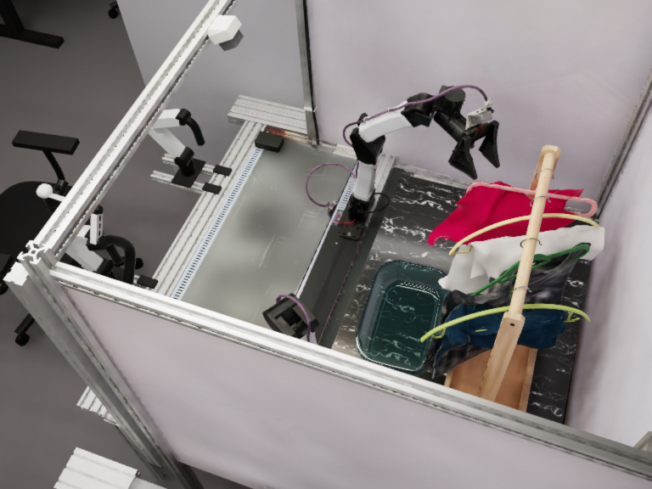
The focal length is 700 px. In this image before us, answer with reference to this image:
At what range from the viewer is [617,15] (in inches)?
72.51

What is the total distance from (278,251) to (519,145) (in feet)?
2.912

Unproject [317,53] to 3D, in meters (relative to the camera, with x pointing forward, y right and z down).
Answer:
(2.331, -0.027, -0.641)

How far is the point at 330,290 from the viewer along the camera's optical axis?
7.438ft

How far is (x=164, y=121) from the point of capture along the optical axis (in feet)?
7.694

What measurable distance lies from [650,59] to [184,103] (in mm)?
1844

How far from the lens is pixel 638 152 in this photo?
202.0 centimetres

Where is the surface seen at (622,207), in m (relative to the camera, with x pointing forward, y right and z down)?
(2.049, 0.873, -0.109)

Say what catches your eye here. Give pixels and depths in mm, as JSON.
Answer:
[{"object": "black box", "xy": [272, 139], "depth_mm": 2616}]

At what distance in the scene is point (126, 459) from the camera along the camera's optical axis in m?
2.753

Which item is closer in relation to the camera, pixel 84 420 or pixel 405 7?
pixel 405 7

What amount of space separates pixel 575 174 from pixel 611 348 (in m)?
0.829

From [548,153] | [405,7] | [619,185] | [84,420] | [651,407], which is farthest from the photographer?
[84,420]

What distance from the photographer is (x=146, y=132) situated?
1.372 metres

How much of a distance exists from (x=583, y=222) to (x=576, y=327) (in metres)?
0.414

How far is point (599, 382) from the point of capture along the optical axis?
1.729 metres

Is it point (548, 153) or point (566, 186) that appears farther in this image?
point (566, 186)

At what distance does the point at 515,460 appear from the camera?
116.0 centimetres
